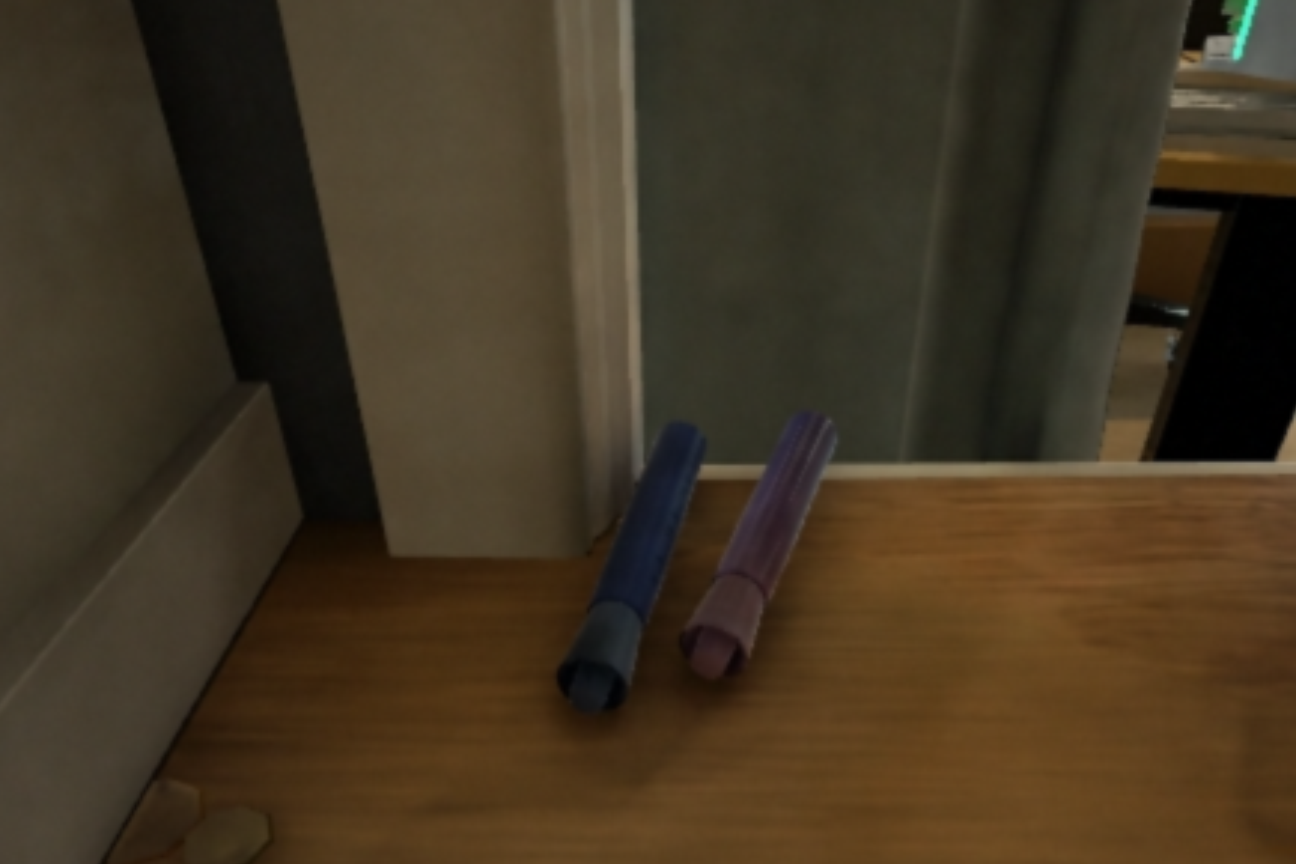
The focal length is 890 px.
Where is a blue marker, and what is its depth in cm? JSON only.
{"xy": [648, 504], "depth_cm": 26.9}
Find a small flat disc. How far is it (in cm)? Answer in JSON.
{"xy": [207, 847], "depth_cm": 19.1}
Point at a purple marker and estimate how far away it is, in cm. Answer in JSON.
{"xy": [755, 534], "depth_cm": 25.6}
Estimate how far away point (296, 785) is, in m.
0.207
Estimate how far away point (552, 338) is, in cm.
24.0
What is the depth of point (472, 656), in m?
0.241
